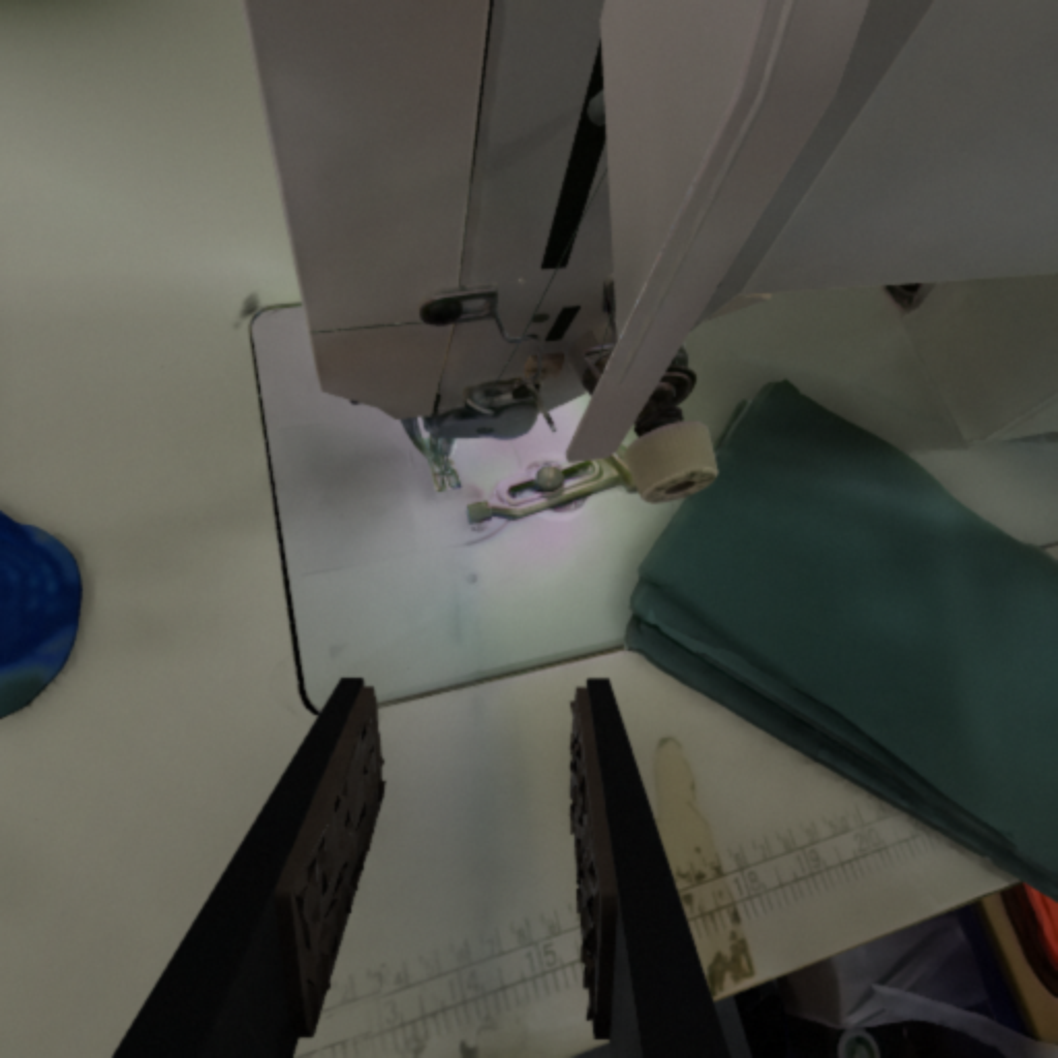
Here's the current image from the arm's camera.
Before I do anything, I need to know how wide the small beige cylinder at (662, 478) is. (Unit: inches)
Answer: approx. 0.8 inches
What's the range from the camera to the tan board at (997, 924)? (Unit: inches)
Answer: approx. 18.9 inches
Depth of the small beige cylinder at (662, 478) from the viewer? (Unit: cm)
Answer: approx. 15.1 centimetres
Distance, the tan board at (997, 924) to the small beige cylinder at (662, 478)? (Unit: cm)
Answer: approx. 53.3 centimetres
